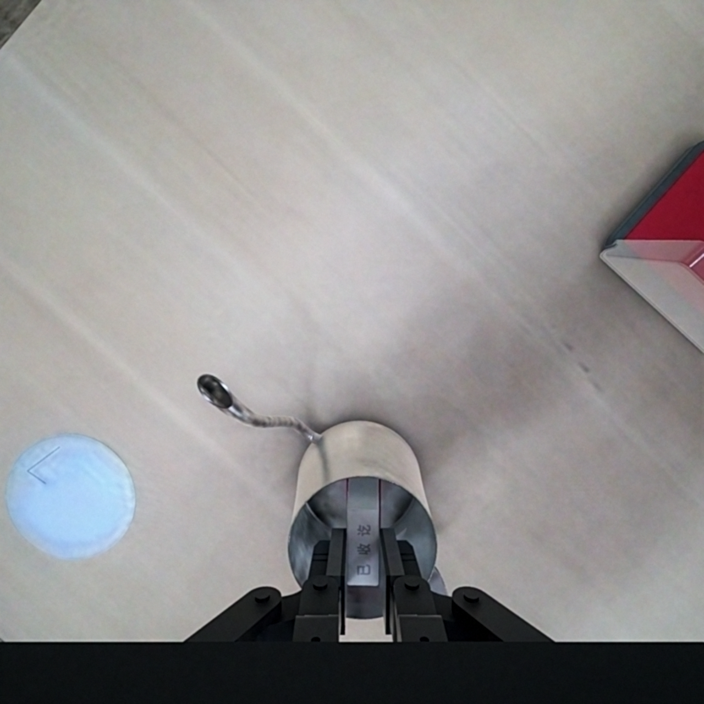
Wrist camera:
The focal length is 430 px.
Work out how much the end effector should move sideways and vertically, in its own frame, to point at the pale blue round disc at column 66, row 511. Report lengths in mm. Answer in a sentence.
The sideways and vertical offset from the gripper's axis to the pale blue round disc at column 66, row 511 is 177mm to the left and 16mm down.

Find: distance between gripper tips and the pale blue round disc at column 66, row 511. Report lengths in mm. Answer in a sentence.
The fingertips are 194mm from the pale blue round disc at column 66, row 511.

